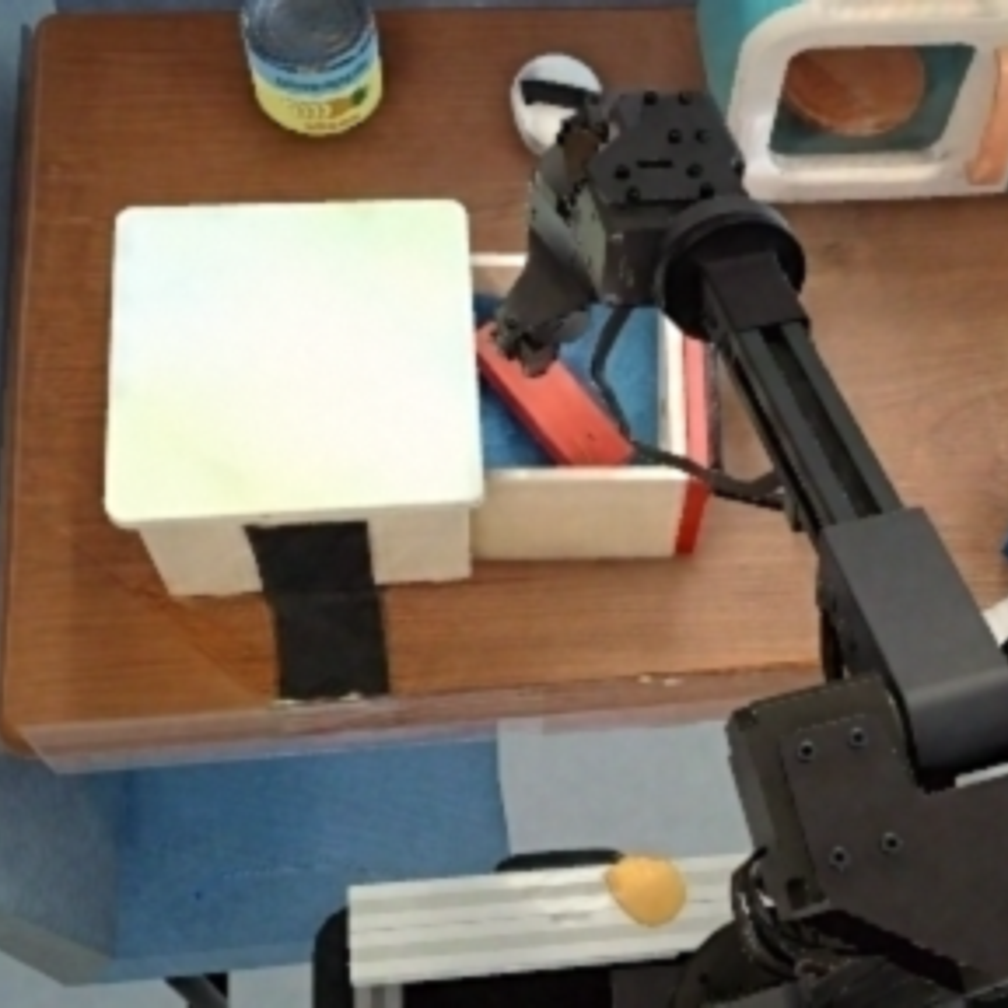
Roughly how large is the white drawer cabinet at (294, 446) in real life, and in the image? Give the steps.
Real span ~ 21.7 cm
Endpoints: (294, 203), (294, 699)
Apparent span = 699 - 203 = 496 px
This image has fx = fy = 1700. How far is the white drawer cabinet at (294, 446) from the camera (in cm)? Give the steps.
Distance = focal length * real span / apparent span = 1700 * 21.7 / 496 = 74.4 cm
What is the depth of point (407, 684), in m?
0.758
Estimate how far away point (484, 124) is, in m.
0.888
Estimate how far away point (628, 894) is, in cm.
71.7
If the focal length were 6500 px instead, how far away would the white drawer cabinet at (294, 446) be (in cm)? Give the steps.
Distance = focal length * real span / apparent span = 6500 * 21.7 / 496 = 284.4 cm
